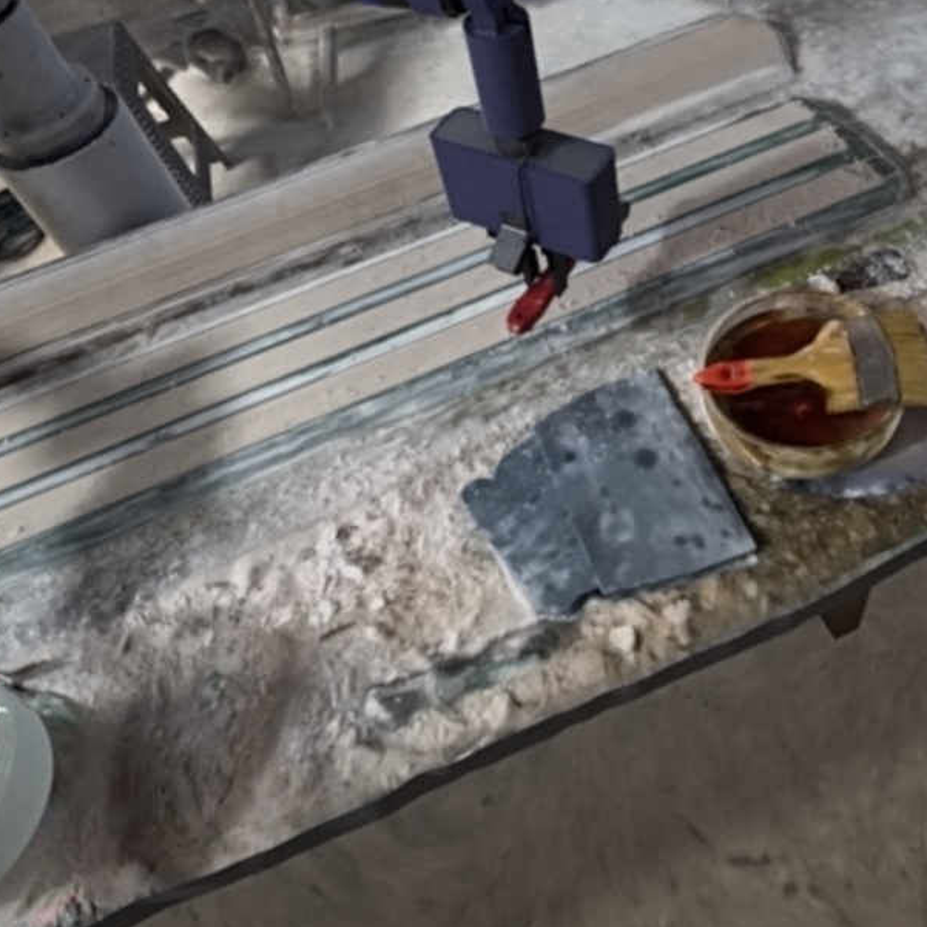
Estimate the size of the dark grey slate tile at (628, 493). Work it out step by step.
Real size ≈ 19.4 cm
Opposite edges: (505, 562), (704, 452)
Size in pixels = √((704 − 505)² + (562 − 452)²) = 227 px
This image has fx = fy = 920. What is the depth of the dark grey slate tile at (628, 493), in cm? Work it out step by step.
Depth = focal length × real size ÷ size in pixels = 920 × 19.4 ÷ 227 = 78.6 cm
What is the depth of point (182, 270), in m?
1.00
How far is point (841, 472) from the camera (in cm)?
77.1
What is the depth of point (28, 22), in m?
0.95
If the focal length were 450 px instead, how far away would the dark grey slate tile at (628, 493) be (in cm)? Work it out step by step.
Depth = focal length × real size ÷ size in pixels = 450 × 19.4 ÷ 227 = 38.5 cm
